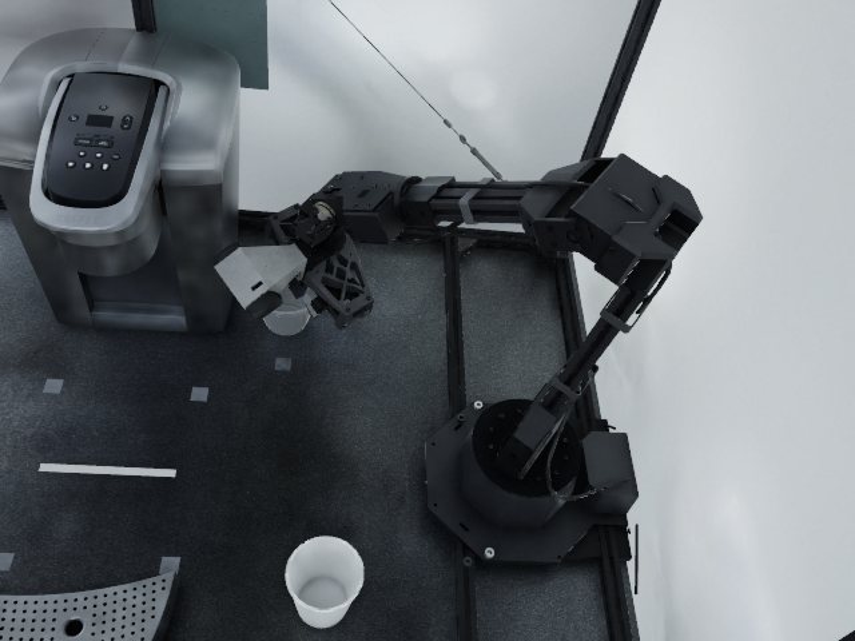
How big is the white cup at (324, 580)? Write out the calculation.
True span: about 7.5 cm
Edges: (292, 596), (362, 562)
Span in the image = sqrt((362 - 292)^2 + (596 - 562)^2) = 78 px
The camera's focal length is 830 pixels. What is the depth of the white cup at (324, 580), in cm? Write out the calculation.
Distance = focal length * true span / span in the image = 830 * 7.5 / 78 = 79.8 cm
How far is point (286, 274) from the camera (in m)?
0.863
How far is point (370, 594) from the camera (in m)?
0.889
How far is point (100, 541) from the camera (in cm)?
88.7
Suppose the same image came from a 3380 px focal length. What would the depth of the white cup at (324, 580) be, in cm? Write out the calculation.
Distance = focal length * true span / span in the image = 3380 * 7.5 / 78 = 325.0 cm
